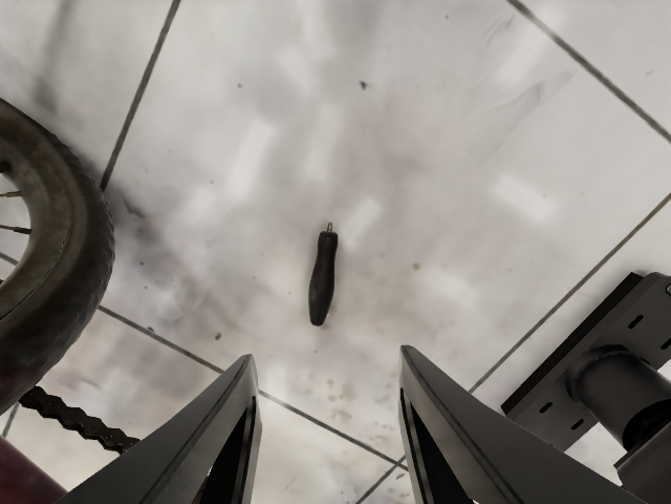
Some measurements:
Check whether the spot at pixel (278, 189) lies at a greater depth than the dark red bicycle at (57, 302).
Yes
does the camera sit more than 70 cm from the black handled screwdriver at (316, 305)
No
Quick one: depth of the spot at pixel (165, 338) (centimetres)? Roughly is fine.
~32 cm
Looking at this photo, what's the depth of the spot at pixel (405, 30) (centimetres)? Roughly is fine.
~23 cm
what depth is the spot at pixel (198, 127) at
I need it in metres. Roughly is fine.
~0.25 m
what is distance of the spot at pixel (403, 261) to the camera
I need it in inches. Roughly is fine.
~11 in
